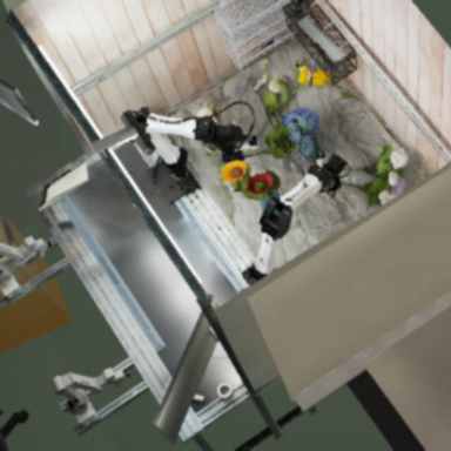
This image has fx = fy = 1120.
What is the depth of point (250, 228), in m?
4.303
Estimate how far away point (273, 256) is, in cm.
399.9
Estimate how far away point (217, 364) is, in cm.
409.3
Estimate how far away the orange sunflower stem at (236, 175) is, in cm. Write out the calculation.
Real span ~ 10.1 cm
Edges: (223, 174), (250, 177)
Apparent span = sqrt((250 - 223)**2 + (177 - 174)**2) = 27 px
Distance = focal length * real span / apparent span = 1120 * 10.1 / 27 = 419.0 cm
